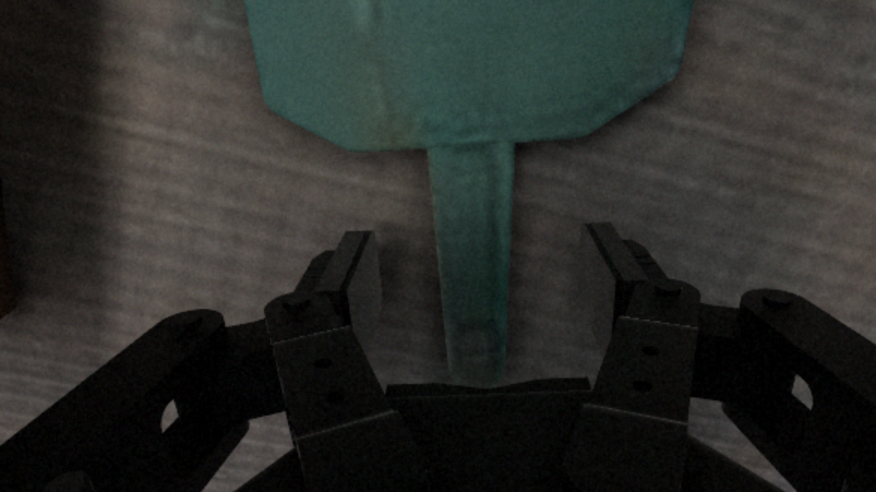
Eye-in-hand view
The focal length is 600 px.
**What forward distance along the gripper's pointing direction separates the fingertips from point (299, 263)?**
approximately 25 millimetres

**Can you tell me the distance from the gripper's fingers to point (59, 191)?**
approximately 121 millimetres

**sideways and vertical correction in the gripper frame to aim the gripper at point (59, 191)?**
118 millimetres to the left and 13 millimetres up

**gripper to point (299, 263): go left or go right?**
left

